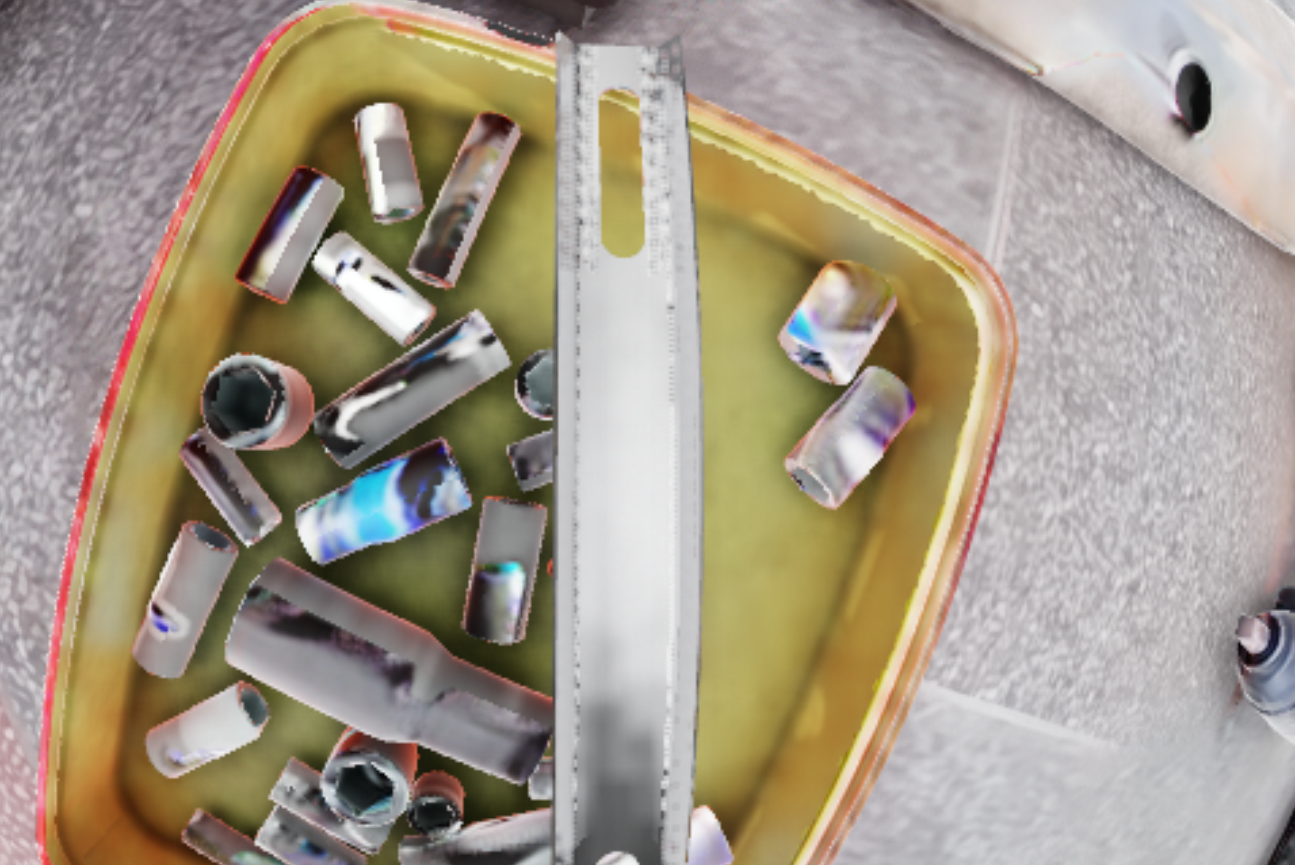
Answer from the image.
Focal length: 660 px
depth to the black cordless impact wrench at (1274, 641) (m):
0.196
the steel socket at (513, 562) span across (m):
0.018
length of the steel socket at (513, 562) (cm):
4.1
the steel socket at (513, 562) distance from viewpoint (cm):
17.8
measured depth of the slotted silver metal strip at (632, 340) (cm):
9.8
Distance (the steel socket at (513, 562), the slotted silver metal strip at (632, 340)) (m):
0.095
